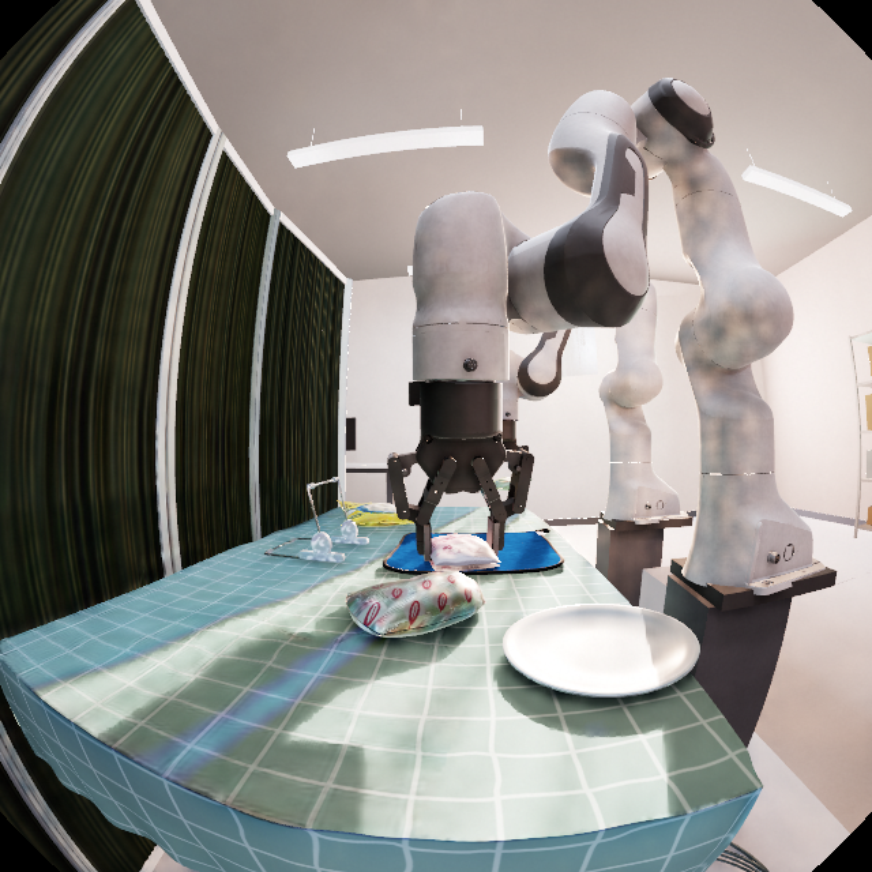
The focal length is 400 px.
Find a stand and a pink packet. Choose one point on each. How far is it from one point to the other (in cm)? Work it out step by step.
Stand: at (323, 542), depth ≈ 63.1 cm
Pink packet: at (446, 559), depth ≈ 33.5 cm
Gap in the image plane ≈ 21.0 cm
Depth gap = 63.1 - 33.5 = 29.6 cm
Distance = √(gap in the image plane² + depth gap²) = √(21.0² + 29.6²) = 36.3 cm
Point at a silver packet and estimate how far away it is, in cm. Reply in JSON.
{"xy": [427, 597], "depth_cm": 38.5}
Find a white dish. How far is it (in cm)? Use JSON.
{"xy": [664, 657], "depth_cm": 26.8}
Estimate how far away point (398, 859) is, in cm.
11.8
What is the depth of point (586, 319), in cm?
29.5
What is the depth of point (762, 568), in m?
0.347
